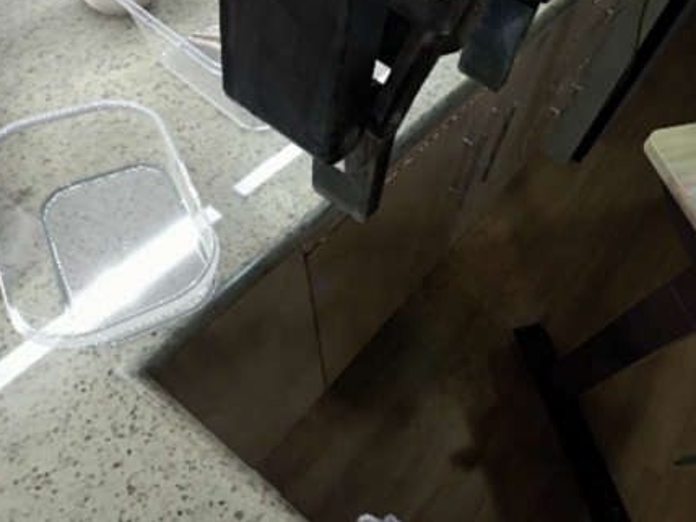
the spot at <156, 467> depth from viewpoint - 13.1 inches
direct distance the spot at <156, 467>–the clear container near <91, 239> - 7.5 inches
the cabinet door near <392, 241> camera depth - 30.7 inches
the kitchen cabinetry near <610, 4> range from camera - 39.6 inches
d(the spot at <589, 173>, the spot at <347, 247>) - 51.5 inches
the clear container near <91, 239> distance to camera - 16.3 inches
